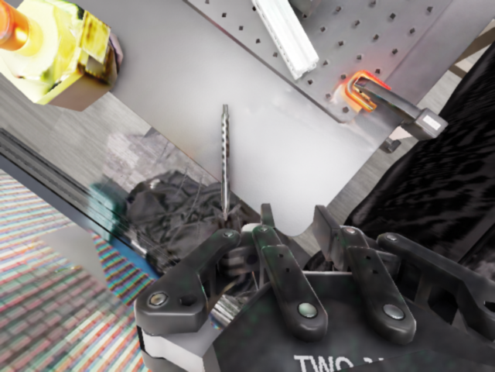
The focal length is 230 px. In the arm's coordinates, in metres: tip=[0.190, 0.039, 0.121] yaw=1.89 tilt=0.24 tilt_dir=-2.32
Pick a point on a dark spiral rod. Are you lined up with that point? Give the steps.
Dark spiral rod: pixel (224, 115)
Where the gripper would land: (286, 193)
Offset right in the image ≈ -0.076 m
Offset up in the image ≈ 0.094 m
Image right, in the arm's axes = (cos(yaw), sin(yaw)) = (cos(1.89), sin(1.89)) = (-0.314, 0.949)
Image up, in the arm's axes = (-sin(yaw), cos(yaw)) = (-0.949, -0.314)
Move = offset right * image right + offset up * image up = -0.076 * (-0.314, 0.949) + 0.094 * (-0.949, -0.314) = (-0.065, -0.102) m
Target = tip + move = (0.190, 0.039) + (-0.065, -0.102) = (0.125, -0.063) m
Length of the move = sqrt((-0.065)^2 + (-0.102)^2) = 0.121 m
Lined up (within 0.02 m)? 0.121 >= 0.02, so no
